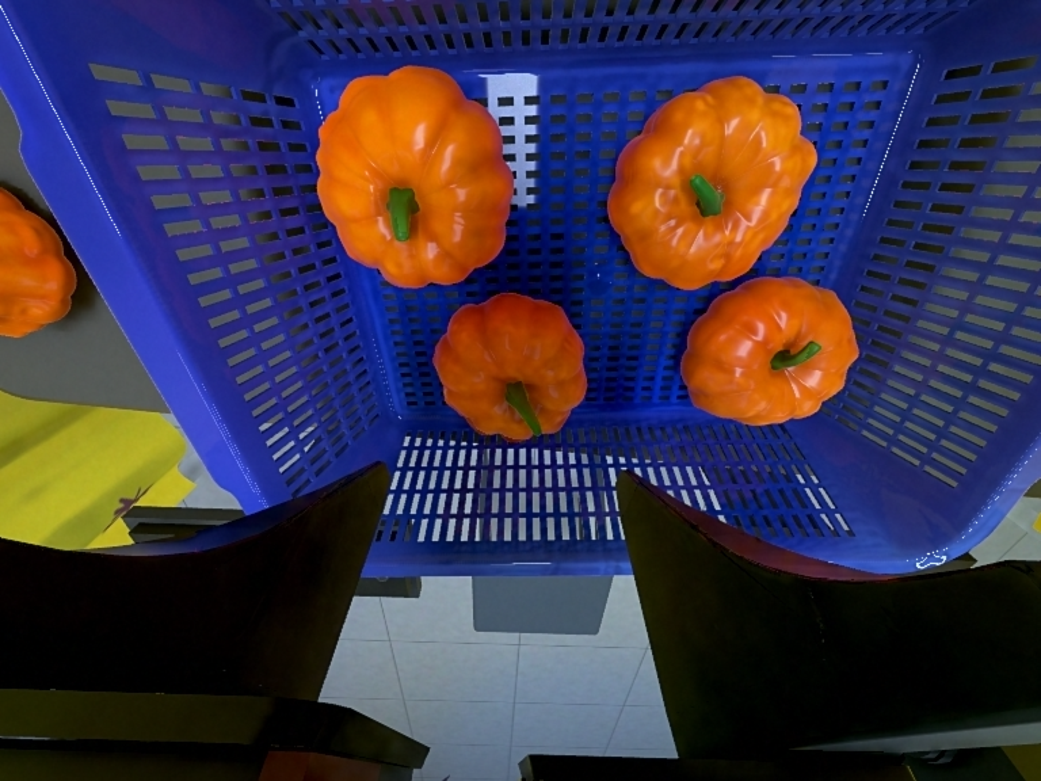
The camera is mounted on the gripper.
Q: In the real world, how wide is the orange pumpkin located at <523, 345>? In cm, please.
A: Best guess: 8cm.
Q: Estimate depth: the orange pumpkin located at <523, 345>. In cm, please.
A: Its depth is about 19cm.
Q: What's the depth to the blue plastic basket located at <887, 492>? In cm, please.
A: I'd say 20cm.
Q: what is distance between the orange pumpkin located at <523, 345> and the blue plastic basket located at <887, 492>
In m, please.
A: ~0.21m
